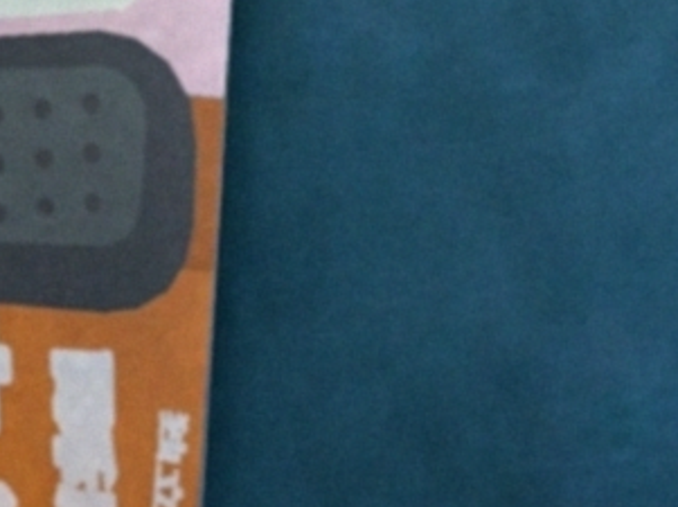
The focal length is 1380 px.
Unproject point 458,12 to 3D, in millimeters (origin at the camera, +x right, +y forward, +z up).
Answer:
(21, 245, 43)

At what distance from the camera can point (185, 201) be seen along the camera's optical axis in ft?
0.656

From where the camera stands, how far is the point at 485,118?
248mm

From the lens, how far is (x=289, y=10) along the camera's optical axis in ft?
0.799

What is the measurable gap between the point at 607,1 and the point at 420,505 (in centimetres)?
9.8

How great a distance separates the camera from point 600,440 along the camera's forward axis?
25.7cm

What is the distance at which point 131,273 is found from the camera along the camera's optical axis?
0.202 meters

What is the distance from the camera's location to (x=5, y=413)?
0.205 meters

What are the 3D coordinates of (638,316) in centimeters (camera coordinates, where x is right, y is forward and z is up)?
(5.5, 25.4, -1.1)

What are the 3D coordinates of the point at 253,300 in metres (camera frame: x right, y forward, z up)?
(-0.016, 0.251, -0.009)

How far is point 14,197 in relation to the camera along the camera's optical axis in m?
0.200

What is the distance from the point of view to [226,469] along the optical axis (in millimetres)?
256

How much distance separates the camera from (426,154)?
0.815 feet

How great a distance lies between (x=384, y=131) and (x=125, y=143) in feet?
0.206
